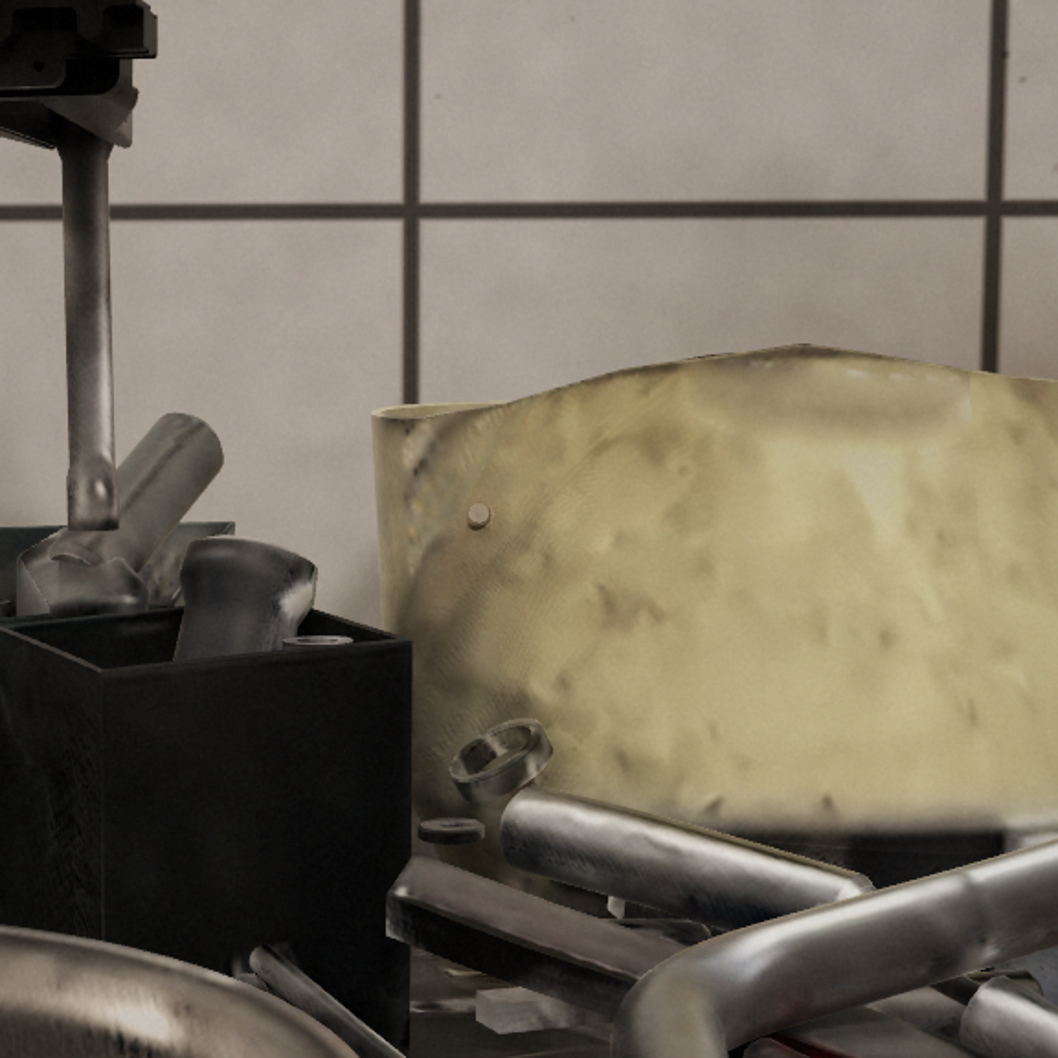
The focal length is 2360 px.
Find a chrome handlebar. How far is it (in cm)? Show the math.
Location: (943, 910)
Opposite edges: (904, 883), (936, 983)
Apparent size = √((936 − 904)² + (983 − 883)²) = 105 px
Actual size ≈ 2.1 cm
Distance = focal length × actual size ÷ apparent size = 2360 × 2.1 ÷ 105 = 47.2 cm
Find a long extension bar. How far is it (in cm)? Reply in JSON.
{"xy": [85, 498], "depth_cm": 58.7}
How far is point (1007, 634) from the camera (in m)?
0.619
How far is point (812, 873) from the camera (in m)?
0.524
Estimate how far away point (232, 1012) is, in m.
0.311
